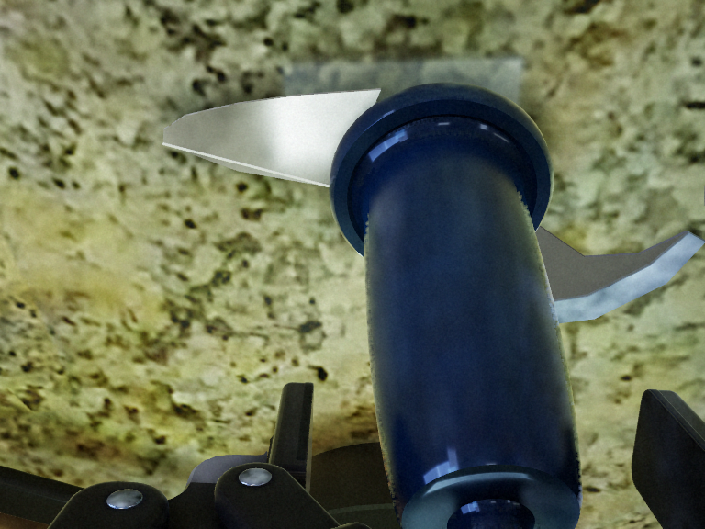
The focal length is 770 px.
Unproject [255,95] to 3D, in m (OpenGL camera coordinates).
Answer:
(-0.028, 0.049, -0.223)

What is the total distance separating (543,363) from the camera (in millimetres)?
148

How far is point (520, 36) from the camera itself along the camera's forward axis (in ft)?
0.695

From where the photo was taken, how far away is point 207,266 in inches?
10.35

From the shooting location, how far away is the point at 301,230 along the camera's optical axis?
0.830 ft

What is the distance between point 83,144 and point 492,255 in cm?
13.6

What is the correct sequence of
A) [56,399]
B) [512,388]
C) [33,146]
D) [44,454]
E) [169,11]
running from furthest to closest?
[44,454] → [56,399] → [33,146] → [169,11] → [512,388]

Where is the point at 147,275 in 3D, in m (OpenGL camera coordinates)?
(-0.071, -0.004, -0.265)

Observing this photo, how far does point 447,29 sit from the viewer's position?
0.692 ft

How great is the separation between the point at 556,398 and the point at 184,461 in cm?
22.3

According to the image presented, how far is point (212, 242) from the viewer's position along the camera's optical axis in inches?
10.10

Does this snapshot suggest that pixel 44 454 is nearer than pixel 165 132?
No

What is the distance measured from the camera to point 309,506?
10.7cm

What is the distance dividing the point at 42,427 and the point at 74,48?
0.170m

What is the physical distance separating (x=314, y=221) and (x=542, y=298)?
0.341ft

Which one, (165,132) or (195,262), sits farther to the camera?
(195,262)

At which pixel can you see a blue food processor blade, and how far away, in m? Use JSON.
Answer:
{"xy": [449, 342], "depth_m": 0.148}

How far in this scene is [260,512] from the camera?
105 mm
